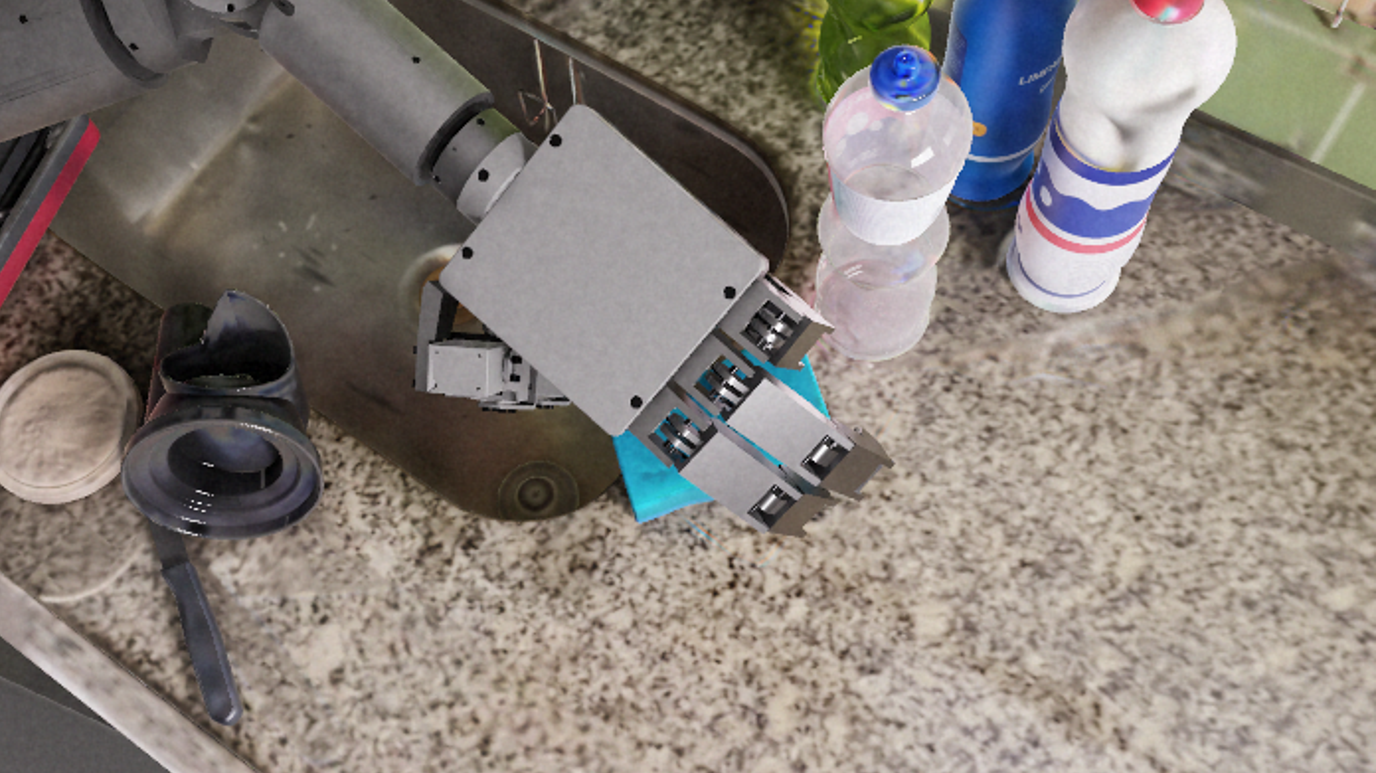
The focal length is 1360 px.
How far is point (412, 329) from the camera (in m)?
0.959
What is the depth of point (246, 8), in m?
0.577
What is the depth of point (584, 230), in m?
0.556
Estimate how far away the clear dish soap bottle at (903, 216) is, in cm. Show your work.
Physical size ≈ 6.2 cm
Edge pixels: (820, 209), (948, 220)
Apparent size = √((948 − 820)² + (220 − 209)²) = 128 px
Depth = focal length × physical size / apparent size = 1360 × 6.2 / 128 = 65.9 cm
